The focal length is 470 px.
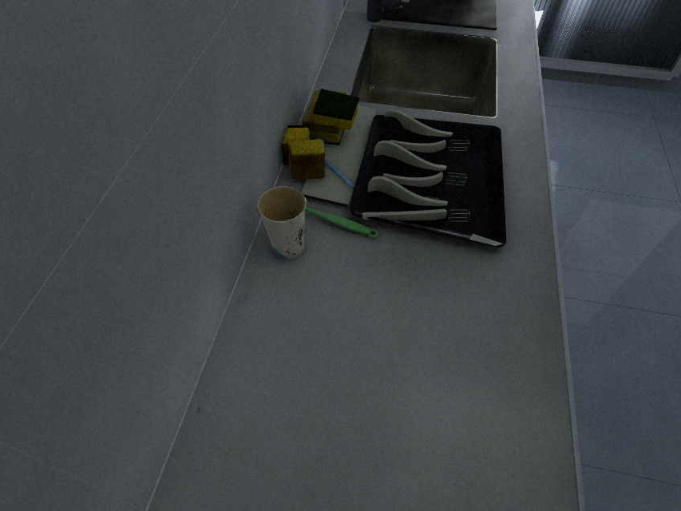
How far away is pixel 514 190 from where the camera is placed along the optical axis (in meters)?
1.03

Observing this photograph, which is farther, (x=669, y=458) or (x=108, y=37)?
(x=669, y=458)

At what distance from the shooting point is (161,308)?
0.60m

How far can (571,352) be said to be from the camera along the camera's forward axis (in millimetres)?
1691

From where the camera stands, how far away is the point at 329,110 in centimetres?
103.1

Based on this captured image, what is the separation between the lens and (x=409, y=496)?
664 millimetres

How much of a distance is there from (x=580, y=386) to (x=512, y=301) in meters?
0.98

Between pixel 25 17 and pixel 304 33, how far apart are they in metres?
0.84

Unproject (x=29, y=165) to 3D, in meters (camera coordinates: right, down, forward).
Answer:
(-0.235, -0.068, 0.348)

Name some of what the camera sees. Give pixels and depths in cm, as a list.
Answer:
- white printed paper cup [291, 202]: 87.6 cm
- yellow sponge [303, 168]: 99.9 cm

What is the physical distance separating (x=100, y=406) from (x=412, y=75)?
137.9cm

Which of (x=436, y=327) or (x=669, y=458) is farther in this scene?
(x=669, y=458)

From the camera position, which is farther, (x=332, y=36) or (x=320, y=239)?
(x=332, y=36)

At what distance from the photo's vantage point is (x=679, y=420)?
155.2 cm

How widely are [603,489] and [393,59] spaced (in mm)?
1475

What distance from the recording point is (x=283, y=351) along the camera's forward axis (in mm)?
793

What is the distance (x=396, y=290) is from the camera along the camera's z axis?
0.87 metres

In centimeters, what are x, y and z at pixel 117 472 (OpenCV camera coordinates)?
(-26.7, 26.0, 55.2)
